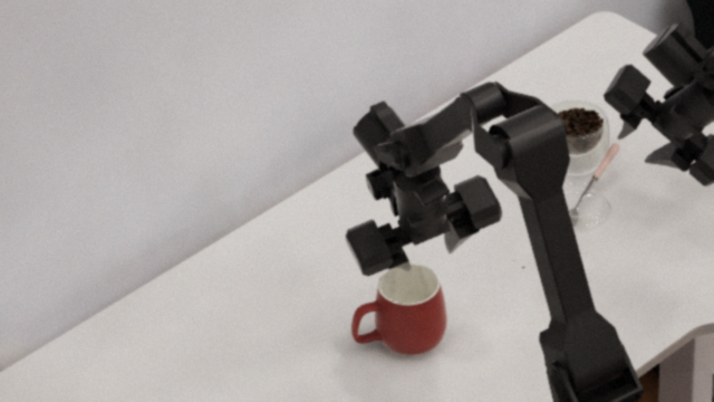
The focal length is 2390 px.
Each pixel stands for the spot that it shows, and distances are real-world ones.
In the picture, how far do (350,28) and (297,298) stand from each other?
390mm

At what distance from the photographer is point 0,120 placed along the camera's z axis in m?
2.896

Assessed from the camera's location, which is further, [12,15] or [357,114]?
[357,114]

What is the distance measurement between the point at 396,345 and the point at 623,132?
1.408 feet

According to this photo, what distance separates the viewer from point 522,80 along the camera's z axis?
3.496m

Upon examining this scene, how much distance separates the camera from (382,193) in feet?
9.532

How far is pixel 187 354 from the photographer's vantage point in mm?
3077

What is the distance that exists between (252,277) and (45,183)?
339 millimetres

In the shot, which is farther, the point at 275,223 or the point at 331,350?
the point at 275,223

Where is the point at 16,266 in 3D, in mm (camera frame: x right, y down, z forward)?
(-431, 83, 3028)

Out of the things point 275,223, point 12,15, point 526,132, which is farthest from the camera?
point 275,223

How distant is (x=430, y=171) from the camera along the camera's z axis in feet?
9.184

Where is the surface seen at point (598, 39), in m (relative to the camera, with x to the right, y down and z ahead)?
(0.360, -0.240, 3.566)

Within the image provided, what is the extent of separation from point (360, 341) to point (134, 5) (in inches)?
20.10

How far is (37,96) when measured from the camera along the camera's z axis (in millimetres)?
2921

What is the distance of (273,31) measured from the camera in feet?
10.385

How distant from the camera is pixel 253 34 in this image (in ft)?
10.303
